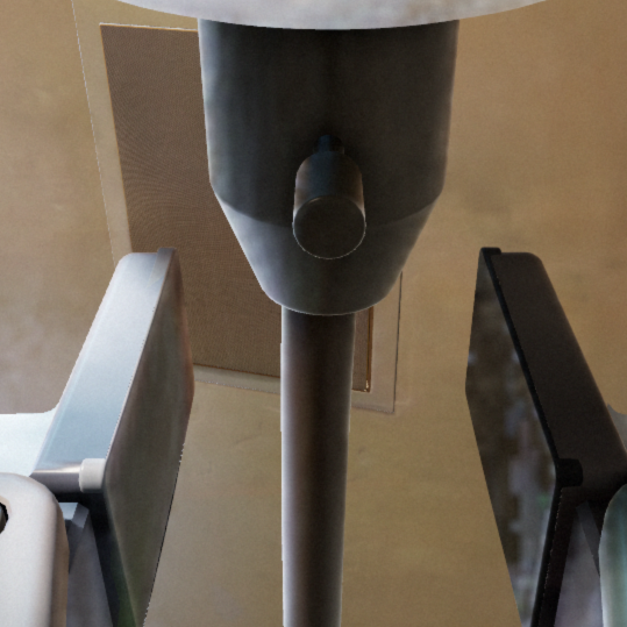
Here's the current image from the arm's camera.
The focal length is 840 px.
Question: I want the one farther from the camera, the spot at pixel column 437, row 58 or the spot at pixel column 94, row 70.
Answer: The spot at pixel column 94, row 70

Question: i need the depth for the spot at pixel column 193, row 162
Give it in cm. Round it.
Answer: 67 centimeters

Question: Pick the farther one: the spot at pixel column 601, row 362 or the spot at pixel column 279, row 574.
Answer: The spot at pixel column 279, row 574

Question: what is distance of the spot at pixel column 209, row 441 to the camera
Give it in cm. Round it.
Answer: 85 centimeters

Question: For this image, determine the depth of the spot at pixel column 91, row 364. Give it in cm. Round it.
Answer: 8 centimeters

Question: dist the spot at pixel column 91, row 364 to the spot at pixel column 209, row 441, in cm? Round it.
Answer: 79 centimeters

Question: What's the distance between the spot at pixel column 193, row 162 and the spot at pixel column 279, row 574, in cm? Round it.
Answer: 49 centimeters

